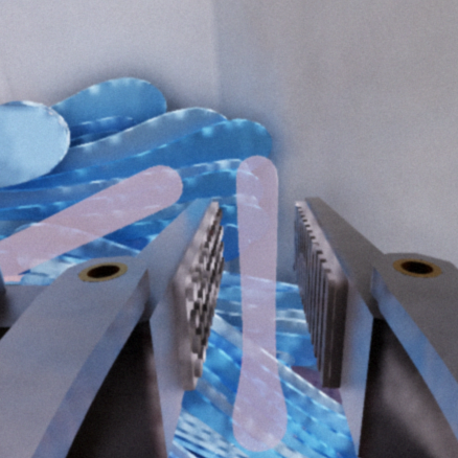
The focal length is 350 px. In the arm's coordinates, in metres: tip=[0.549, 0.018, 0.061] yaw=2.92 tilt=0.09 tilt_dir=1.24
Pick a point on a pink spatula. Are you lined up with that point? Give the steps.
Pink spatula: pixel (266, 403)
Going straight down, the gripper lands at: (258, 229)
Gap right in the picture ~ 0.002 m
Gap up in the picture ~ -0.072 m
Picture right, in the arm's axes = (cos(yaw), sin(yaw)) = (cos(2.92), sin(2.92)) = (-0.976, 0.220)
Picture up, in the arm's axes = (-sin(yaw), cos(yaw)) = (-0.220, -0.976)
Move = gap right * picture right + gap up * picture up = 0.002 * (-0.976, 0.220) + (-0.072) * (-0.220, -0.976) = (0.014, 0.071) m
New position = tip + move = (0.549, 0.018) + (0.014, 0.071) = (0.563, 0.089) m
Distance to move = sqrt(0.014**2 + 0.071**2) = 0.072 m
Lined up (within 0.02 m)? 0.072 >= 0.02, so no
